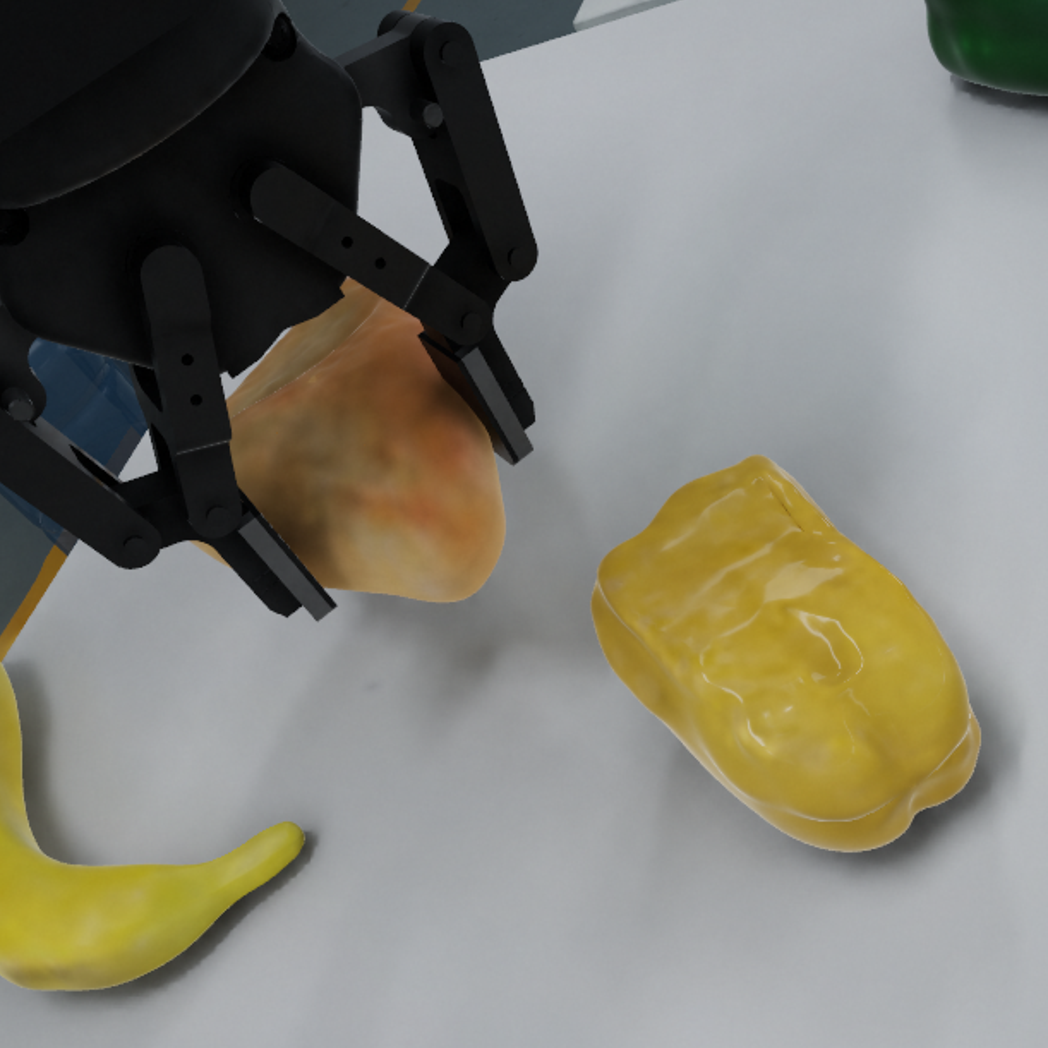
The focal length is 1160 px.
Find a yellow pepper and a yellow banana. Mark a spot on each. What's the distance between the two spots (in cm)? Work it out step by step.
Yellow pepper: at (740, 606), depth ≈ 25.3 cm
Yellow banana: at (18, 927), depth ≈ 31.2 cm
Gap in the image plane ≈ 20.5 cm
Depth gap = 31.2 − 25.3 = 5.9 cm
Total distance = √(gap in the image plane² + depth gap²) = √(20.5² + 5.9²) = 21.3 cm
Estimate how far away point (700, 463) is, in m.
0.368
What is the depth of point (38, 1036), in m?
0.324
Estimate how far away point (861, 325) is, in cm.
38.1
